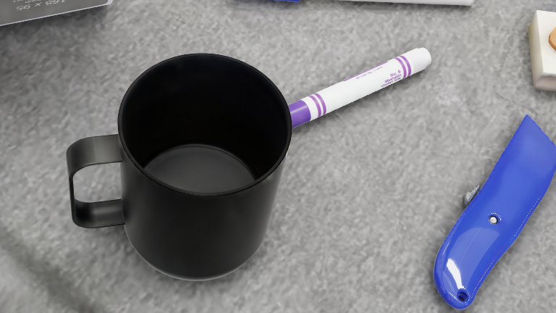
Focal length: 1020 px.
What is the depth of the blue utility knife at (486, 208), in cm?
57.9
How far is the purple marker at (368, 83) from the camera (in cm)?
62.1
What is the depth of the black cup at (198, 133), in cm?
53.6
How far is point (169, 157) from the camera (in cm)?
55.8
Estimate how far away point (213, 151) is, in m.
0.564
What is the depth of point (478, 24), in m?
0.680
